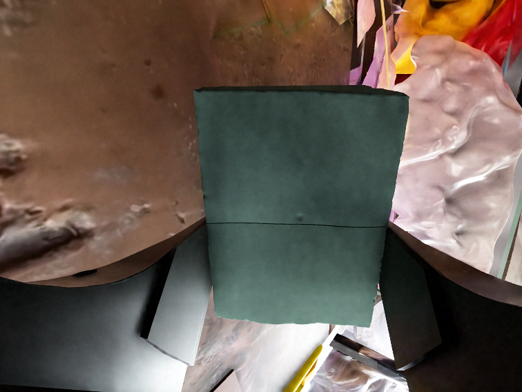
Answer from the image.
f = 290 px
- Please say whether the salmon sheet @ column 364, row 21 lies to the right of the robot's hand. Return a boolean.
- true
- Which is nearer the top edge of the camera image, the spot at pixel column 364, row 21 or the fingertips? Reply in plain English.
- The spot at pixel column 364, row 21 is closer to the top edge than the fingertips.
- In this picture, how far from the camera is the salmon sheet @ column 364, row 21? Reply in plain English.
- In camera coordinates, the salmon sheet @ column 364, row 21 has a depth of 11.7 inches.
